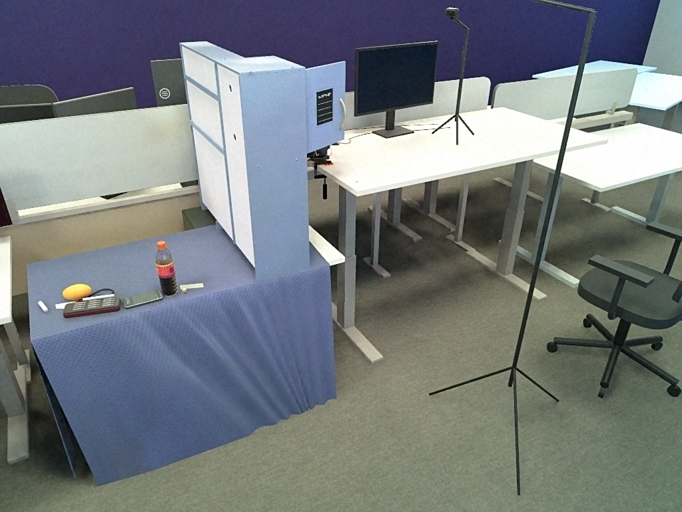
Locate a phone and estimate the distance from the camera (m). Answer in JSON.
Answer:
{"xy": [130, 304], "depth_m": 1.955}

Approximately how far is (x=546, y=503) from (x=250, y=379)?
1307 millimetres

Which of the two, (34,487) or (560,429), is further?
(560,429)

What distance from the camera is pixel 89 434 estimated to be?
2.006m

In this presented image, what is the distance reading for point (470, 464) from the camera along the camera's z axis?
2224 millimetres

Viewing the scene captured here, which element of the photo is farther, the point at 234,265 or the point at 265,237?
the point at 234,265

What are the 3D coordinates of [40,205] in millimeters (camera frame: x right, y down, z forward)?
(-1405, -238, 2430)

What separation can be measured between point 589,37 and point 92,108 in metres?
2.281

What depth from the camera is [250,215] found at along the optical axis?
1972mm

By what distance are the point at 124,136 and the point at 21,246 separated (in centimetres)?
72.0

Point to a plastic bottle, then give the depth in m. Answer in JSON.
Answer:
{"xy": [168, 265], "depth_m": 1.954}

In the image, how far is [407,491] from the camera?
2.109 metres

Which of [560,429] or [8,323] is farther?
[8,323]

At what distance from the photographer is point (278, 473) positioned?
217.6cm

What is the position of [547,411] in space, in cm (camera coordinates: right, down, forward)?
(99.1, 74.2, 249.3)

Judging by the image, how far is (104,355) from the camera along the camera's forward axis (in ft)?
6.281

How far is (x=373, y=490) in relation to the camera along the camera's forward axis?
2.111 m

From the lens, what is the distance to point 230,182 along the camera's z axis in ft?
7.053

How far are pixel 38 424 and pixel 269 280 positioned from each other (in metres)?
1.315
